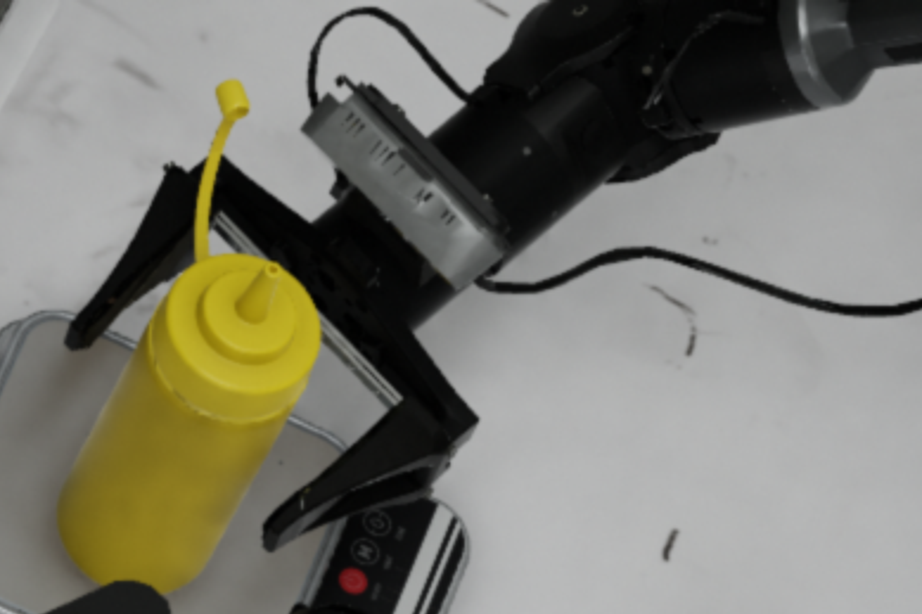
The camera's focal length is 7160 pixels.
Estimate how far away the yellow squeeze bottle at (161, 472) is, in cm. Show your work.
Real span: about 6.2 cm
Endpoints: (90, 433), (234, 513)
Span in the image = sqrt((234 - 90)^2 + (513 - 433)^2) = 165 px
Depth = focal length * real span / span in the image = 7160 * 6.2 / 165 = 269.0 cm
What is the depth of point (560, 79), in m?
2.711
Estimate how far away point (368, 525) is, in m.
2.813
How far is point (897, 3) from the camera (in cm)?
266.6
